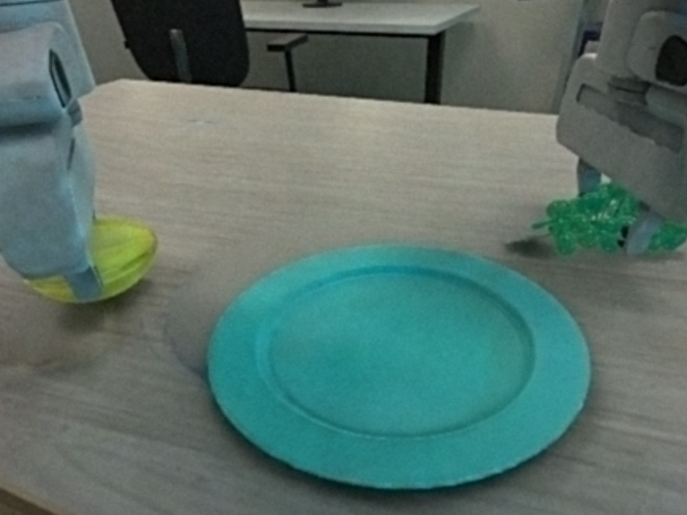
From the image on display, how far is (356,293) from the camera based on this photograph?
1.245 ft

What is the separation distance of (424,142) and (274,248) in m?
0.346

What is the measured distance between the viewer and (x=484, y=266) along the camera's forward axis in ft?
1.288

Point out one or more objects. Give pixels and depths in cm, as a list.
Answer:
- green grapes (566, 229): 42.0 cm
- turquoise plate (340, 359): 30.9 cm

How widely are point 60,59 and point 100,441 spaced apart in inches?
8.23

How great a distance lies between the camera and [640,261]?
41.7 cm

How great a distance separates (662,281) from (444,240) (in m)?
0.184

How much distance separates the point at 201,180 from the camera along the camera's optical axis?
2.057 ft

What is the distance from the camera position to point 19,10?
28.9cm

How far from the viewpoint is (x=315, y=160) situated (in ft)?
2.223

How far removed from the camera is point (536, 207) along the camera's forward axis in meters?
0.522

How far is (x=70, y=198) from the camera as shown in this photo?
275mm

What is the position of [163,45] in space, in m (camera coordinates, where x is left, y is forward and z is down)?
(0.617, 1.947, -0.672)

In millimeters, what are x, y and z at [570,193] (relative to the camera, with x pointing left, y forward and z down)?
(-253, 551, -54)
